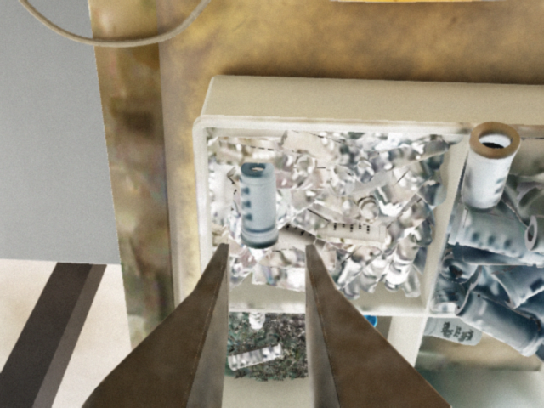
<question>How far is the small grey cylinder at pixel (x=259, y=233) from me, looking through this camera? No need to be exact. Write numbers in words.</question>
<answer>eight inches</answer>
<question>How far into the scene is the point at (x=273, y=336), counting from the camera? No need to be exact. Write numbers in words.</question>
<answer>eleven inches</answer>
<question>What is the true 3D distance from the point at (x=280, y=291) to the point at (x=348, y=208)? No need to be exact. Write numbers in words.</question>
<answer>two inches</answer>
